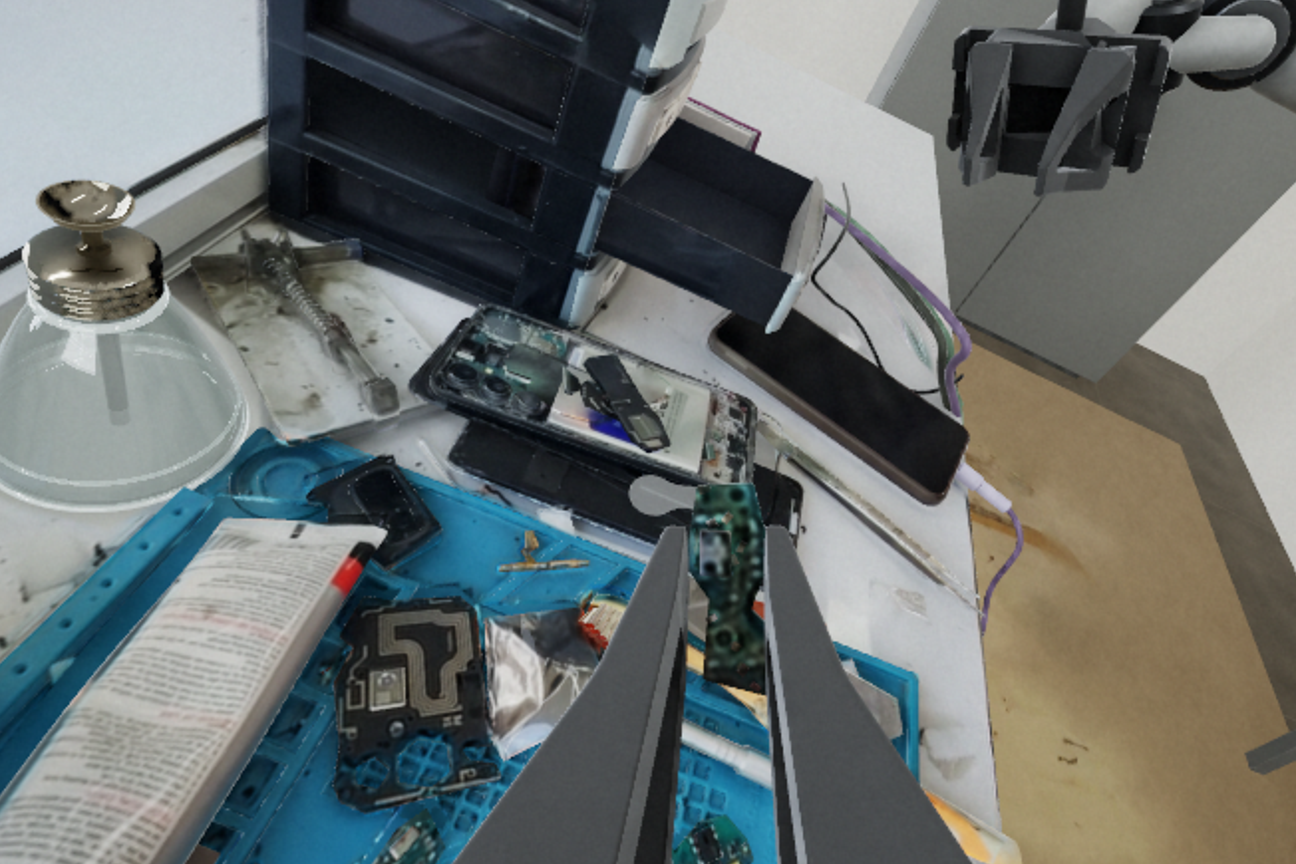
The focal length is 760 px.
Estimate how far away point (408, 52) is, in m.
0.342
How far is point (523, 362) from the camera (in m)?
0.378
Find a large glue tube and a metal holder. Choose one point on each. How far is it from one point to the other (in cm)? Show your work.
Large glue tube: pixel (64, 825), depth ≈ 17.6 cm
Metal holder: pixel (334, 362), depth ≈ 33.2 cm
Offset across the image ≈ 11.1 cm
Depth offset = 33.2 − 17.6 = 15.6 cm
Distance = √(offset across the image² + depth offset²) = √(11.1² + 15.6²) = 19.1 cm
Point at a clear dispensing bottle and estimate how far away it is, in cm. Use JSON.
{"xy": [80, 382], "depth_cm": 24.4}
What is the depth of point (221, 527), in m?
0.271
